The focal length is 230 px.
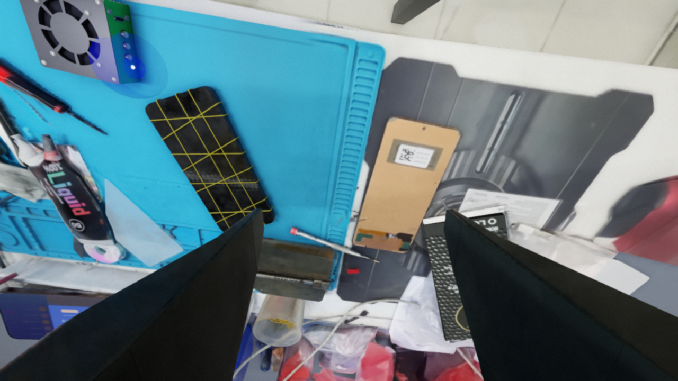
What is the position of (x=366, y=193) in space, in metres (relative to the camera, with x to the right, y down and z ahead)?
(0.033, 0.003, 0.273)

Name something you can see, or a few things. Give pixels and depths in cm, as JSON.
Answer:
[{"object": "dark grey mat", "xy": [534, 135], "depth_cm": 23.9}, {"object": "translucent plastic sheet", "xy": [159, 245], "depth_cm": 32.2}, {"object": "black smartphone", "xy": [218, 174], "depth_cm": 26.0}, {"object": "black glue tube", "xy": [85, 215], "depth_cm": 28.0}, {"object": "tan phone screen panel", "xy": [403, 149], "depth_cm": 24.6}, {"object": "white cable", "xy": [295, 369], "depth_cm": 37.4}]

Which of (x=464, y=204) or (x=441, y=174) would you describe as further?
(x=464, y=204)

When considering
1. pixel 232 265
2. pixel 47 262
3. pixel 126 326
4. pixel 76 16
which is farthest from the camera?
pixel 47 262

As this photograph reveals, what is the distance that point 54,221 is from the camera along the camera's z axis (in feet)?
1.013

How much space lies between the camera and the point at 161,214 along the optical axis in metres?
0.299

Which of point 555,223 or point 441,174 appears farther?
point 555,223

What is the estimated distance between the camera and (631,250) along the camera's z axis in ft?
1.006

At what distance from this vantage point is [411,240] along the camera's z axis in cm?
30.5

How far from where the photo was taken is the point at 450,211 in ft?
0.352

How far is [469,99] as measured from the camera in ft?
0.737

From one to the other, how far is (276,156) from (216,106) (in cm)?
7.4

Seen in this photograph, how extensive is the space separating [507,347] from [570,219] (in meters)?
0.317

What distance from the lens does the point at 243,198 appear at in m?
0.274

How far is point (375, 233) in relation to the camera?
300 mm

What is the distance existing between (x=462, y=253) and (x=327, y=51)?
19.7cm

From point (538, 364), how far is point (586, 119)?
0.923 ft

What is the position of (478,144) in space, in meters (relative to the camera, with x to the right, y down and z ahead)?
(0.147, -0.048, 0.246)
